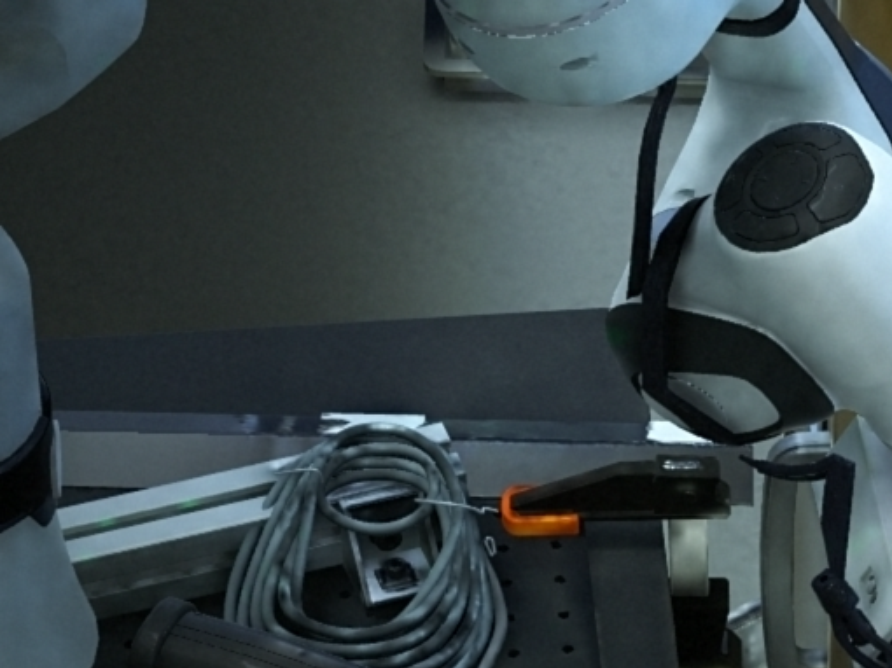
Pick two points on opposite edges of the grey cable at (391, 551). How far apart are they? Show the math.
Physical size: about 11.9 cm
Endpoints: (262, 504), (501, 591)
Size in the image = sqrt((501 - 262)^2 + (591 - 504)^2) = 254 px
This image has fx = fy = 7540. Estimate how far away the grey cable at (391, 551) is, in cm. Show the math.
Depth = focal length * physical size / size in the image = 7540 * 11.9 / 254 = 353.3 cm
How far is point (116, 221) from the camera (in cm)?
493.0
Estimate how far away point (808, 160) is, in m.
3.142
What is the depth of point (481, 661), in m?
3.504
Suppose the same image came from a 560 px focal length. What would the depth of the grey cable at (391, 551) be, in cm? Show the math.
Depth = focal length * physical size / size in the image = 560 * 11.9 / 254 = 26.2 cm
